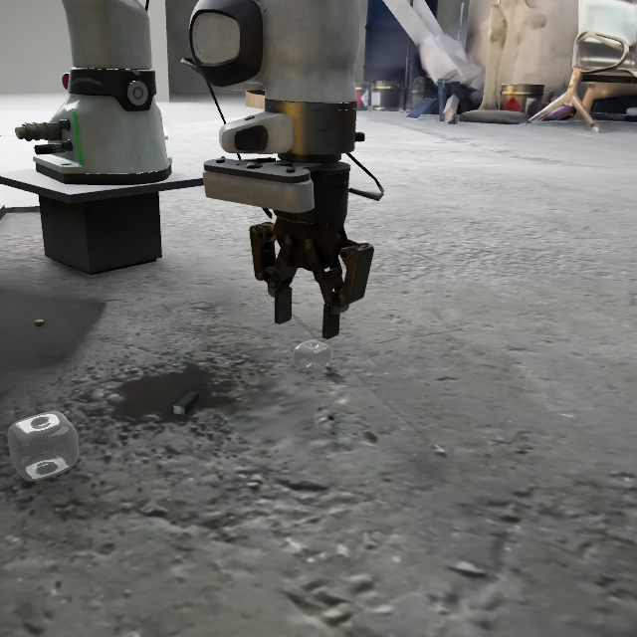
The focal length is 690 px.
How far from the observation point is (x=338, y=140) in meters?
0.636

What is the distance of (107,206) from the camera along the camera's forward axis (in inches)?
39.75

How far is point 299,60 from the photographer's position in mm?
606

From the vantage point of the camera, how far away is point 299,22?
59.4 centimetres

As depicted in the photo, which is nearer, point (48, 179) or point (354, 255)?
point (354, 255)

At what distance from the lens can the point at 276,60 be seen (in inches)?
24.37

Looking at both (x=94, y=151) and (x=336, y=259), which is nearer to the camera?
(x=336, y=259)

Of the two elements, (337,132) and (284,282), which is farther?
(284,282)

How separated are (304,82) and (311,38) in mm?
37

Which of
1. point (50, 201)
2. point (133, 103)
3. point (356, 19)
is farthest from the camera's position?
point (50, 201)

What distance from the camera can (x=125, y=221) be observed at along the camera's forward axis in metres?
1.039

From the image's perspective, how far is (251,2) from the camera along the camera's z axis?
0.617 m

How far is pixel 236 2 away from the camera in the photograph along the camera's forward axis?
0.623 m

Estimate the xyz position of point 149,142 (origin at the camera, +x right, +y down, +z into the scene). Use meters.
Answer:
(-0.244, -0.254, 0.996)

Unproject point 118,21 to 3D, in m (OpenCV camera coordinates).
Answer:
(-0.267, -0.398, 0.922)

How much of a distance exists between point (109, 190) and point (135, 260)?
0.490ft

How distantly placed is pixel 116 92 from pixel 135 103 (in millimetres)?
29

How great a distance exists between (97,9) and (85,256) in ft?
1.105

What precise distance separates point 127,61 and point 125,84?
0.100ft

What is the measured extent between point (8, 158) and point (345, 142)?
1750 millimetres

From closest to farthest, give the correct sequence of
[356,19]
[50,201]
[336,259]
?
[356,19] → [336,259] → [50,201]

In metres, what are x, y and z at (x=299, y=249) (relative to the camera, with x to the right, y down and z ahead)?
(-0.020, -0.070, 0.697)

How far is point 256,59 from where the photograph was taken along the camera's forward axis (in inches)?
24.70
